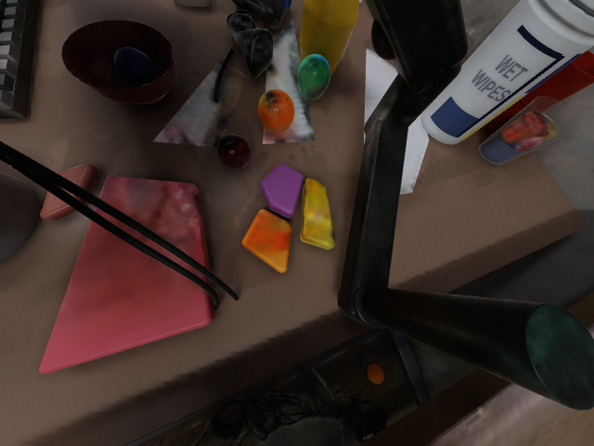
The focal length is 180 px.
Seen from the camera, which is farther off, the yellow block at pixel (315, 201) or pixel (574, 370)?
the yellow block at pixel (315, 201)
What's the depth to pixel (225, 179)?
roughly 265mm
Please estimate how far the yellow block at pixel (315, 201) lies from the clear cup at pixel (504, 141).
roughly 382mm
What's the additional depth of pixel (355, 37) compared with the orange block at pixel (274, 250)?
roughly 185mm
